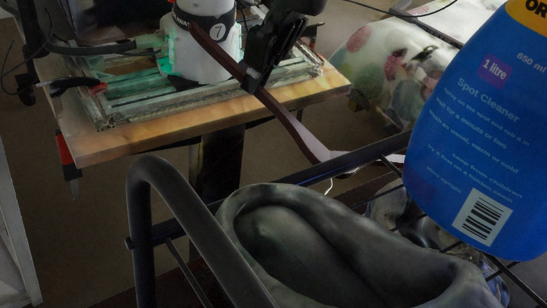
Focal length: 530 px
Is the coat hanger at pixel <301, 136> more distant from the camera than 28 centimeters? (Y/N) Y
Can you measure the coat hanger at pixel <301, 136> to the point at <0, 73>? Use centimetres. 203.2 centimeters
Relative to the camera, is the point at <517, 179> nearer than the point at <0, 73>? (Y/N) Y
